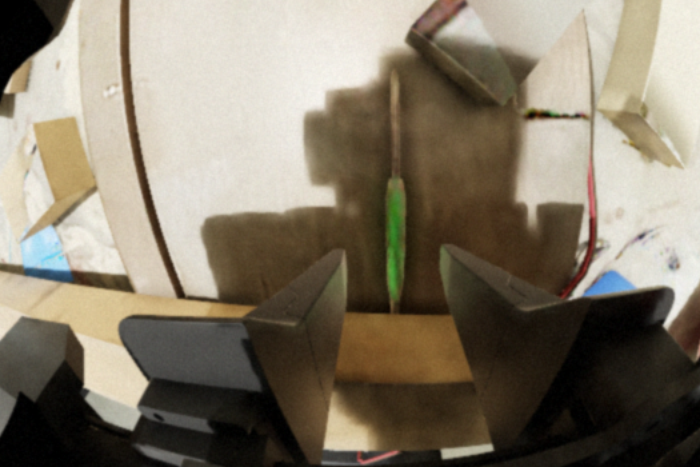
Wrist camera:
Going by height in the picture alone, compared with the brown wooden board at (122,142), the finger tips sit lower.
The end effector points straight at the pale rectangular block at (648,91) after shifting 0.122 meters to the right and 0.085 meters up.
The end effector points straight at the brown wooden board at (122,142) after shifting 0.126 meters to the left and 0.055 meters up.
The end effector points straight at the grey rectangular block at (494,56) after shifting 0.034 meters to the right and 0.076 meters up.
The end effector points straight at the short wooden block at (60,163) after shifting 0.187 meters to the left and 0.056 meters up.
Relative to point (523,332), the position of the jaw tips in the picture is higher.
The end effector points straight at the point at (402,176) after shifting 0.004 meters to the right and 0.027 meters up.
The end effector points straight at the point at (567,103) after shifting 0.079 meters to the right and 0.066 meters up.
